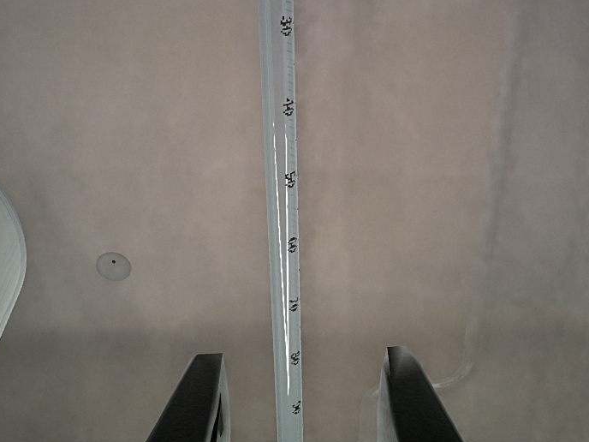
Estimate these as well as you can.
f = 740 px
Would the surface at <583, 102> be more than 10 inches from the camera in this shot?
no

Camera-to-surface at <215, 419> range (inches)?
The distance between the lens and the surface at <215, 419> is 3.6 inches.

In three-dimensional space, how far apart are the surface at <215, 419> and the surface at <342, 39> (inches)?
The Euclidean distance from the surface at <215, 419> to the surface at <342, 39> measures 2.4 inches.

